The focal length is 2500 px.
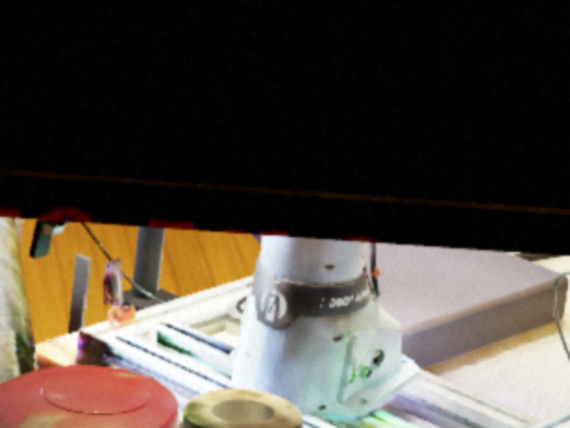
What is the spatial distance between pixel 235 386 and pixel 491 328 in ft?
1.356

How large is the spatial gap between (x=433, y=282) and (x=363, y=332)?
346 millimetres

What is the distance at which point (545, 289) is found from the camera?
3.055 m

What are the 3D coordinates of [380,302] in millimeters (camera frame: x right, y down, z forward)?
(111, 103, 2919)

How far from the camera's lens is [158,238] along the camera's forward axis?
9.760 ft

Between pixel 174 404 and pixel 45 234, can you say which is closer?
pixel 174 404

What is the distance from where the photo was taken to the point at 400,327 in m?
2.857

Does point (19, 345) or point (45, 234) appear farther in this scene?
point (19, 345)

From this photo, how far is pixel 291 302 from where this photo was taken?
2638 millimetres

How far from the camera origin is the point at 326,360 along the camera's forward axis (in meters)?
2.656

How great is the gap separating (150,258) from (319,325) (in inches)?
15.40

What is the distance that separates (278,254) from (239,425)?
36.28 inches

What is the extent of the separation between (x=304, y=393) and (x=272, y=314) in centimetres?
9.2

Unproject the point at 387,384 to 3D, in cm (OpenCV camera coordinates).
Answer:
(11.2, 18.6, 273.9)

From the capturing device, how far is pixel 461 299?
2.969 meters

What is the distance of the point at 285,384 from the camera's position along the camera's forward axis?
2663 millimetres

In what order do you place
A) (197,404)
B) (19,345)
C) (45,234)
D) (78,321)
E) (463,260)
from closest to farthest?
1. (197,404)
2. (45,234)
3. (19,345)
4. (78,321)
5. (463,260)

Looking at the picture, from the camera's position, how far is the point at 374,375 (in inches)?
107.70

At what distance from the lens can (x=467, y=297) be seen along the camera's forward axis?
117.20 inches

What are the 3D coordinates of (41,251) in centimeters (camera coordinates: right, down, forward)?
(-22.3, 3.4, 229.4)

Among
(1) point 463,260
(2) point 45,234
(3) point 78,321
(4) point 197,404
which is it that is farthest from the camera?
(1) point 463,260

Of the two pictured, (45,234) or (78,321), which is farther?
(78,321)

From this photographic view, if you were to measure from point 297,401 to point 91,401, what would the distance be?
0.903 m
